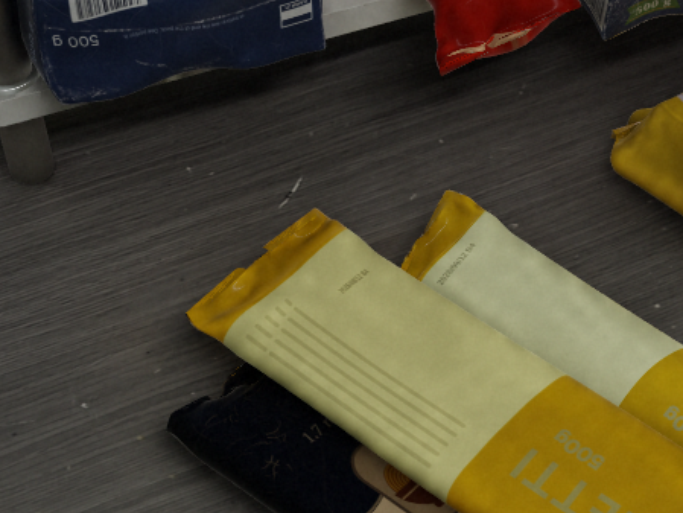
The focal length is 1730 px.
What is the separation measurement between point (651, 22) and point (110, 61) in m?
0.31

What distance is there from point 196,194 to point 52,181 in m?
0.08

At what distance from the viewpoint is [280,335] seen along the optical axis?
0.74m

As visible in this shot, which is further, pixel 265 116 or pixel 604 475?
pixel 265 116

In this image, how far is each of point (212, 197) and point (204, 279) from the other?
0.184 feet

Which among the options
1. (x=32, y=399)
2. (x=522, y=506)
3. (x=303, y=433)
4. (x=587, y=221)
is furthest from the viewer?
(x=587, y=221)

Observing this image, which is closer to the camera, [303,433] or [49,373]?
[303,433]

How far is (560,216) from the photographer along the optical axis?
841mm

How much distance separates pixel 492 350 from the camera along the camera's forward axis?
2.384 ft

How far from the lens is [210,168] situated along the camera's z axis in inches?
34.60

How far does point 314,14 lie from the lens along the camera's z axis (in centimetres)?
82.0

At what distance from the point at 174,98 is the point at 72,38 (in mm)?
131

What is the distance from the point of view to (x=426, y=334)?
0.73 m

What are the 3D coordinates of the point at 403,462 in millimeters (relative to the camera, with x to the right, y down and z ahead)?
(25, 83, 697)

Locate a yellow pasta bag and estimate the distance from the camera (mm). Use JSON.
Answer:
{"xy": [612, 503], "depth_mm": 666}

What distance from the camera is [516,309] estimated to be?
755mm

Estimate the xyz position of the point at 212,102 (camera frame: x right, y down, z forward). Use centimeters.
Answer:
(-6.9, -8.2, 91.4)

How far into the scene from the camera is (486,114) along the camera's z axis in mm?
895
